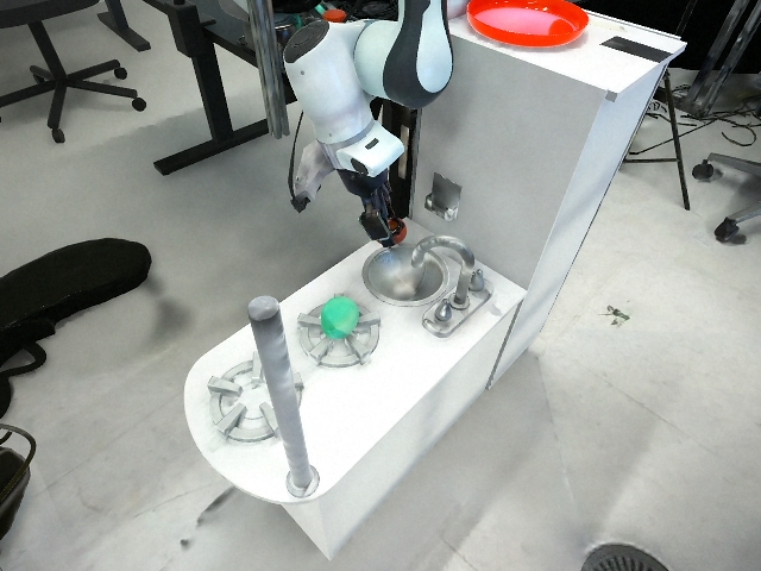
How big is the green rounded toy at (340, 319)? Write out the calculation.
True size: about 6.7 cm
Endpoints: (340, 296), (340, 339)
Size in pixels = 339 - 296 = 43 px
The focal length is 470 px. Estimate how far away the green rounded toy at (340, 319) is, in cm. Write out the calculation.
Distance from the camera = focal length * true size / size in pixels = 470 * 6.7 / 43 = 73.2 cm
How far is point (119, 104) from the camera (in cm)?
218.0
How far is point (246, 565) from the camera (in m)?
0.95
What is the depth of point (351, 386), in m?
0.73
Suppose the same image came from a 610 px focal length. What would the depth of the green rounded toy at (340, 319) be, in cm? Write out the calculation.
Distance from the camera = focal length * true size / size in pixels = 610 * 6.7 / 43 = 95.0 cm
